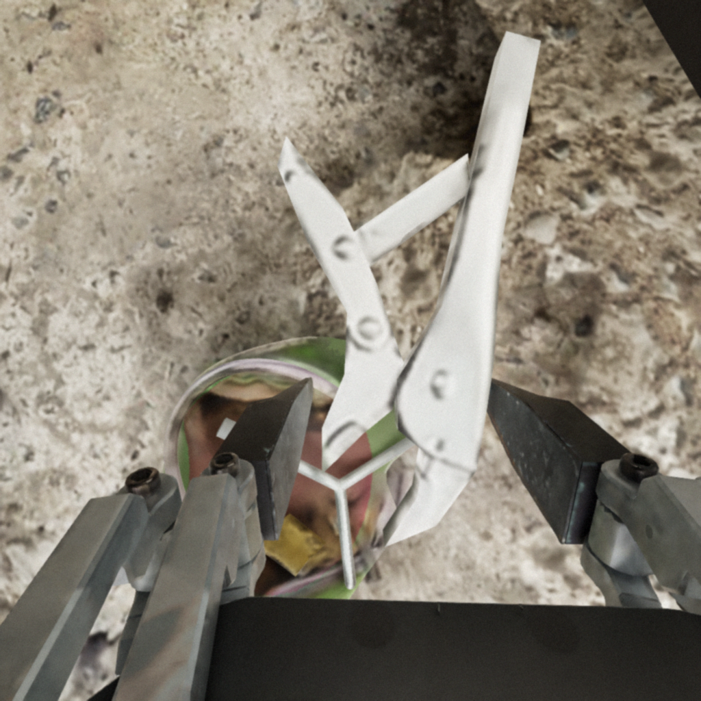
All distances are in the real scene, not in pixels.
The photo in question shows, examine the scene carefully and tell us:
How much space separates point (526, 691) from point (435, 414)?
0.082 m

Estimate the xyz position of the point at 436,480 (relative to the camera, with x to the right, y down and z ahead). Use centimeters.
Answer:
(2.8, 4.2, 11.4)

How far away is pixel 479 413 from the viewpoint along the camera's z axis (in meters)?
0.114

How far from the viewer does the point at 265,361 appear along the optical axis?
0.197 meters

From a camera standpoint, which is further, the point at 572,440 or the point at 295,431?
the point at 295,431

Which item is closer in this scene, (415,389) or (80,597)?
(80,597)

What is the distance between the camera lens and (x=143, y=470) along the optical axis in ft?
0.204

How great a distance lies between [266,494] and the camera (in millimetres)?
74

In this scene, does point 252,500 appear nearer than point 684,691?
No

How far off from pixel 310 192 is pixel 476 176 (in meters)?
0.056

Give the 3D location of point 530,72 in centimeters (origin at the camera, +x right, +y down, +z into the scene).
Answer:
(6.2, -9.6, 12.3)

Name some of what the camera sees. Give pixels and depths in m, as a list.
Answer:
- silver locking pliers [437, 374]: 0.114 m

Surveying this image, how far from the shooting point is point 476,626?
39 mm

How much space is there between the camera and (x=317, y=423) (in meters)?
0.211

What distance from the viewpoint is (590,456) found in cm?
7.0

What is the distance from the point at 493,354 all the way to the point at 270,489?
3.15 inches

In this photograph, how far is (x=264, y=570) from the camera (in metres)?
0.201

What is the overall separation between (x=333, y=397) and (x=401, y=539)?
10.2 cm
